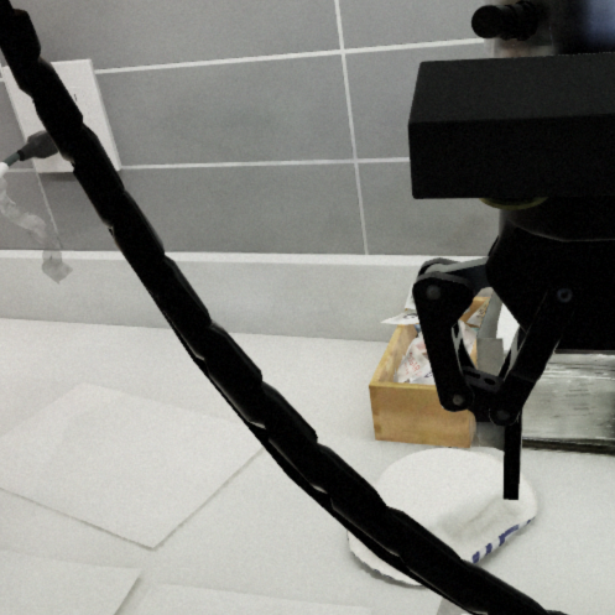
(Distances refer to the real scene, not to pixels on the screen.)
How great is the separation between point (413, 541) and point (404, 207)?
695mm

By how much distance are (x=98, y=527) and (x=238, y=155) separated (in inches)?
16.52

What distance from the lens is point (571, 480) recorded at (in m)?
0.663

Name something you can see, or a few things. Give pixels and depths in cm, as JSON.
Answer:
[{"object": "white paper sheet", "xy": [109, 438], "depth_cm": 82.2}]

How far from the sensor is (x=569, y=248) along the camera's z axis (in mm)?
305

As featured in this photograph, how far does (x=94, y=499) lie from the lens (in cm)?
73.3

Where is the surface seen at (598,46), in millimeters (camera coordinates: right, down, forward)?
(85, -75, 252)

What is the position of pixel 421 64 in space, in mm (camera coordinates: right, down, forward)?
(32, -66, 239)

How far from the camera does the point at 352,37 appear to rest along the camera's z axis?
799mm

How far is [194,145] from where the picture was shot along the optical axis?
91.6 centimetres

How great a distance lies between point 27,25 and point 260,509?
53.8 cm

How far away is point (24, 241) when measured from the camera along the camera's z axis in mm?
1081

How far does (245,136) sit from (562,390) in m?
0.426

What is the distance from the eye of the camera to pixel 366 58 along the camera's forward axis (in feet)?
2.632

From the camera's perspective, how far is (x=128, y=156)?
3.138 feet
